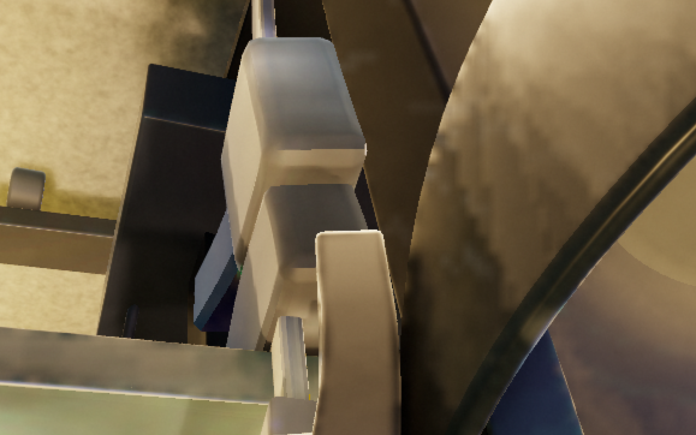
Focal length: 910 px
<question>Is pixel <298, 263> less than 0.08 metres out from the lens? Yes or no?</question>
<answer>No</answer>
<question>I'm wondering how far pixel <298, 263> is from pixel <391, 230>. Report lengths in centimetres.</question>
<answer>24.4 centimetres</answer>
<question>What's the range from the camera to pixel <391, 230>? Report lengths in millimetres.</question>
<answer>443 millimetres</answer>
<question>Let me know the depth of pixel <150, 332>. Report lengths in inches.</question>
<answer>42.8 inches</answer>
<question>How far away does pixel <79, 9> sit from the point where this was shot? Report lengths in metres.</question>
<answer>1.027 metres</answer>
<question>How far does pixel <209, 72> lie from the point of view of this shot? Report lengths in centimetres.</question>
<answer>110.1 centimetres</answer>
